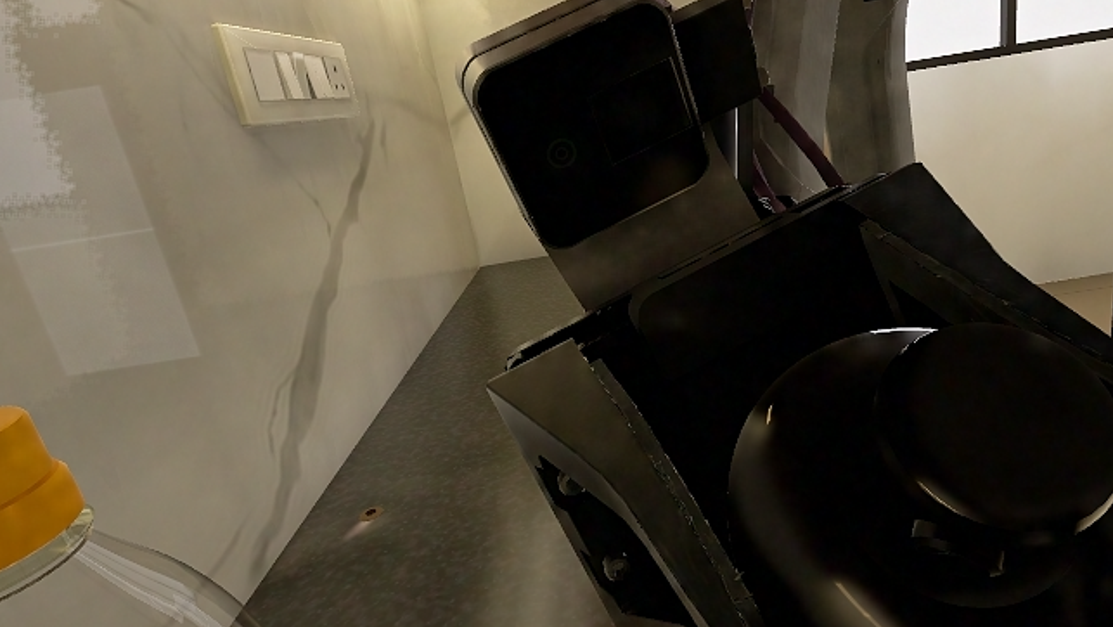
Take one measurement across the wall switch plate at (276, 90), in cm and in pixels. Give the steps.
True size: about 9.2 cm
Opposite edges: (282, 34), (290, 122)
Size in pixels = sqrt((290 - 282)^2 + (122 - 34)^2) = 88 px
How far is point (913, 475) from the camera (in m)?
0.062
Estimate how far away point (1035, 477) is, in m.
0.059
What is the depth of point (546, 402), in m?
0.124
